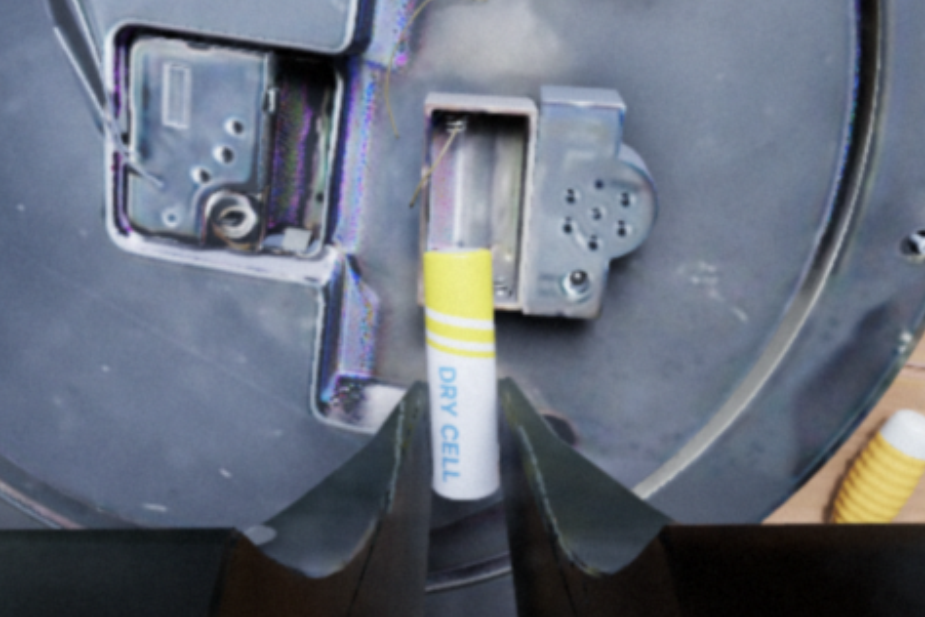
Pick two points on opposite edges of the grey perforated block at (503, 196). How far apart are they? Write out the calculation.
True size ≈ 6.1 cm
Edge pixels: (416, 190), (659, 208)
Apparent size = √((659 - 416)² + (208 - 190)²) = 244 px
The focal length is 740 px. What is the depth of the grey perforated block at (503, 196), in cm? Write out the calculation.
Depth = focal length × true size / apparent size = 740 × 6.1 / 244 = 18.5 cm
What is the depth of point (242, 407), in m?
0.210
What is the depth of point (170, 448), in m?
0.217
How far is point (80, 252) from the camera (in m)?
0.199
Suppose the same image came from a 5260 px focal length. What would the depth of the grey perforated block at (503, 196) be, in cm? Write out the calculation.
Depth = focal length × true size / apparent size = 5260 × 6.1 / 244 = 131.5 cm
